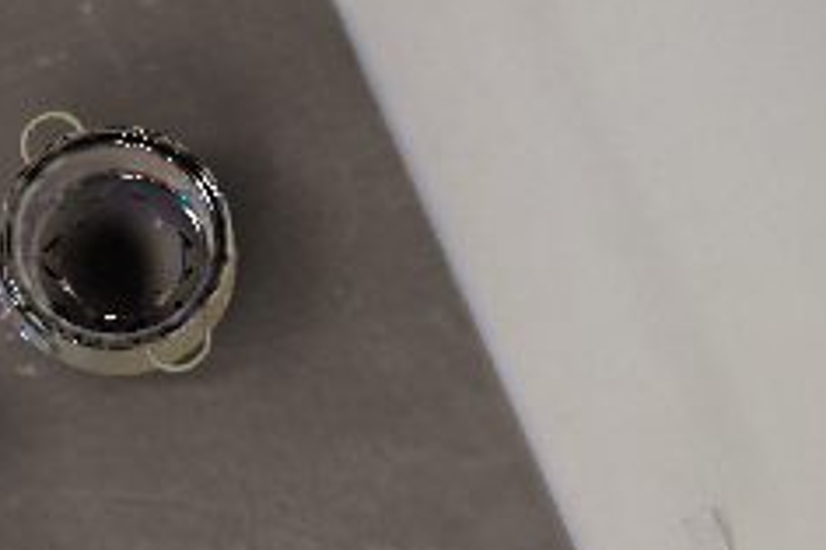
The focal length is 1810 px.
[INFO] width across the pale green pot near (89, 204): 0.25 m
